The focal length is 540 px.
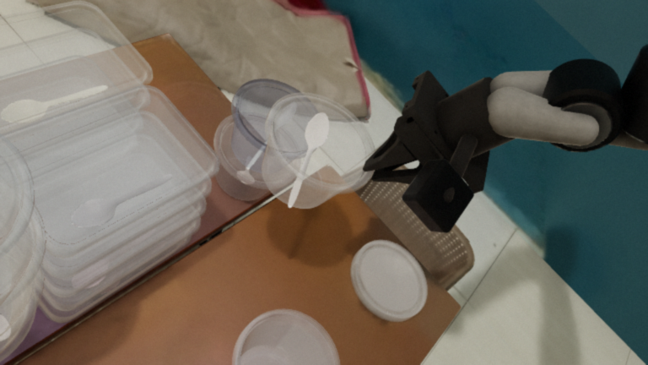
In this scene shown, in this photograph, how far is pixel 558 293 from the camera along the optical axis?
1368mm

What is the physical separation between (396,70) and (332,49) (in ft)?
0.586

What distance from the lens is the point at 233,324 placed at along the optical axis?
0.636 metres

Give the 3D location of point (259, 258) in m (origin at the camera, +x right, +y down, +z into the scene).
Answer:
(-0.084, 0.098, 0.702)

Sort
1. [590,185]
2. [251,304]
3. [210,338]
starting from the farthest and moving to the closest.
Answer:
[590,185], [251,304], [210,338]

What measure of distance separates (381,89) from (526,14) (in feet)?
1.425

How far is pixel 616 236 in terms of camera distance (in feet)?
4.175

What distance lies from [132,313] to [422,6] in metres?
1.020

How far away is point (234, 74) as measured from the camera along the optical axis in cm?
123.2

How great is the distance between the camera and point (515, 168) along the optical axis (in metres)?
1.350

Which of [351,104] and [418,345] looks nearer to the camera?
[418,345]

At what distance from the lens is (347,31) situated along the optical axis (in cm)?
143.4

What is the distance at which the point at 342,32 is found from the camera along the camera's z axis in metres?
1.428

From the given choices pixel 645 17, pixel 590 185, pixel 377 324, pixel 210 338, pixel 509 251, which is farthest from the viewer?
pixel 509 251

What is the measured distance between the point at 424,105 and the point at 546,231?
105.8 centimetres

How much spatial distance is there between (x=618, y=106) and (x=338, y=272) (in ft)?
1.450

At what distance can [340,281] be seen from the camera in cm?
73.9

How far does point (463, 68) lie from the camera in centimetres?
131.8

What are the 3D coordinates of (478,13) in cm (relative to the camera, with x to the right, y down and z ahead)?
(35.4, -38.5, 123.7)

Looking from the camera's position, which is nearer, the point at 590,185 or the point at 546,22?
the point at 546,22

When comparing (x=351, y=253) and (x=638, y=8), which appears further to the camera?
(x=638, y=8)

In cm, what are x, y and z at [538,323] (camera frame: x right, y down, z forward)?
(50.7, 33.2, 127.7)

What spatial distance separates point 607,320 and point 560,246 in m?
0.229
